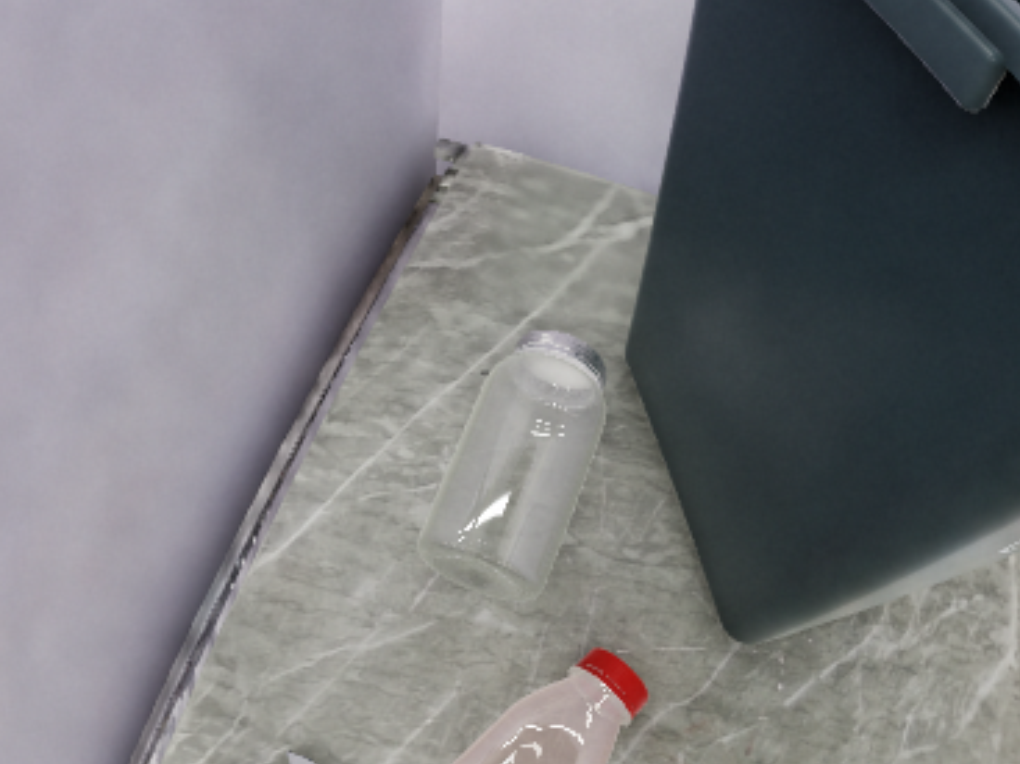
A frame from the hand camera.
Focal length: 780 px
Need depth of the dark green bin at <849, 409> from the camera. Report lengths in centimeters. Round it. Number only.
24

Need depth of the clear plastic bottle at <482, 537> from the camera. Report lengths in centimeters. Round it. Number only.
36

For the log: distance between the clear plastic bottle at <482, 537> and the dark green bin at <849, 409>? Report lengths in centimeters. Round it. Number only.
18

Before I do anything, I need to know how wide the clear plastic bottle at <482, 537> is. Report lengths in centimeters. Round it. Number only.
7

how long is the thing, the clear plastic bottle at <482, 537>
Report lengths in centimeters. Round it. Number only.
14

